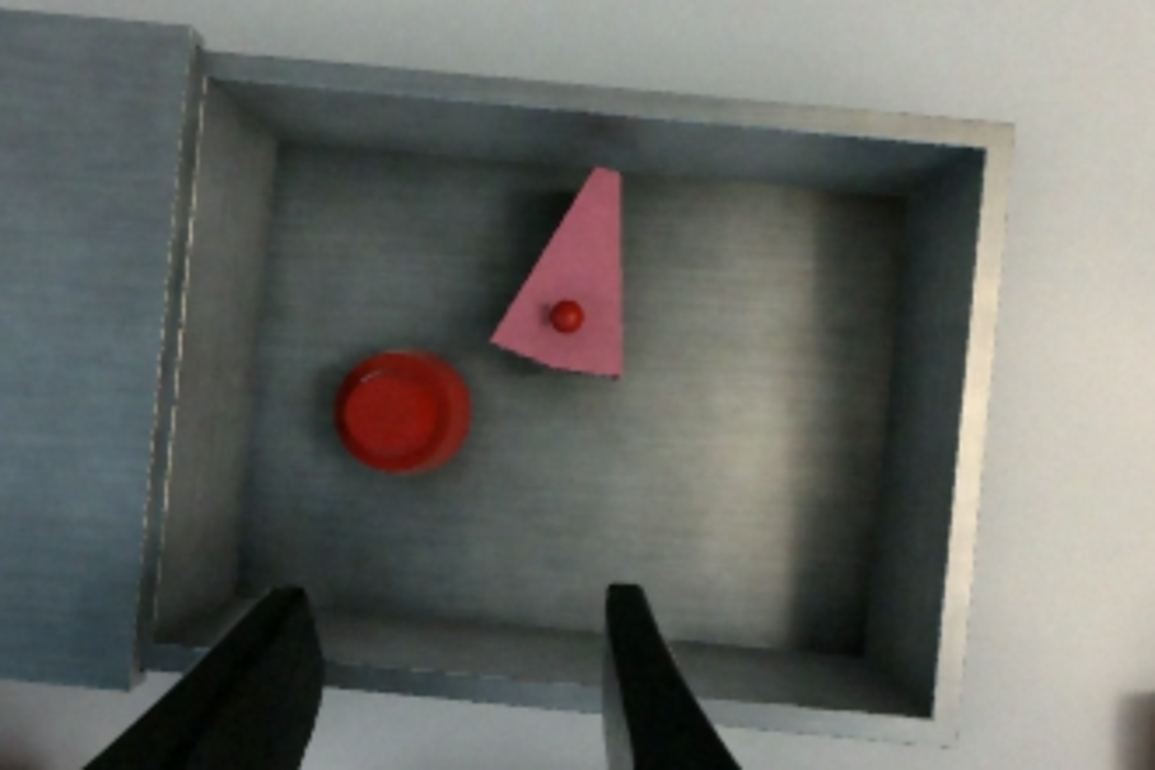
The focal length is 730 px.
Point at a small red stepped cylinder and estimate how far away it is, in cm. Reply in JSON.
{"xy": [414, 390], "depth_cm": 17.2}
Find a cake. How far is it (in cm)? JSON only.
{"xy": [572, 271], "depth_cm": 17.1}
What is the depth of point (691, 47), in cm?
20.5
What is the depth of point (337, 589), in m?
0.197
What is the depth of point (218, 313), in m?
0.175
